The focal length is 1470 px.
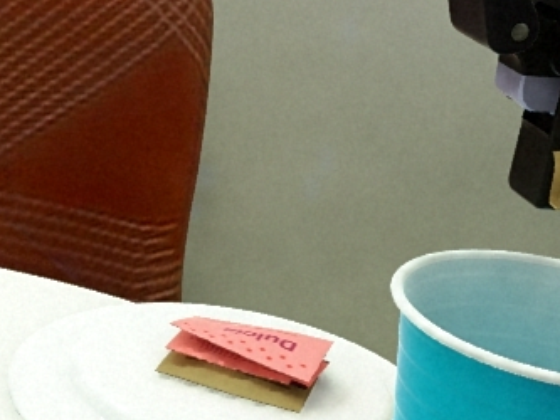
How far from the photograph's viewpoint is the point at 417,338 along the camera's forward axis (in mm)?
430

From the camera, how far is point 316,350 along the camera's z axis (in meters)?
0.609

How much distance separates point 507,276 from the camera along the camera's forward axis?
0.488 meters

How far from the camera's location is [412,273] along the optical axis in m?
0.462

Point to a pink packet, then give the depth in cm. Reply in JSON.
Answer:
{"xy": [253, 340], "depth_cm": 60.7}

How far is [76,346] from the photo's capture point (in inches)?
24.40

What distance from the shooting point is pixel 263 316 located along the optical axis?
67.5cm
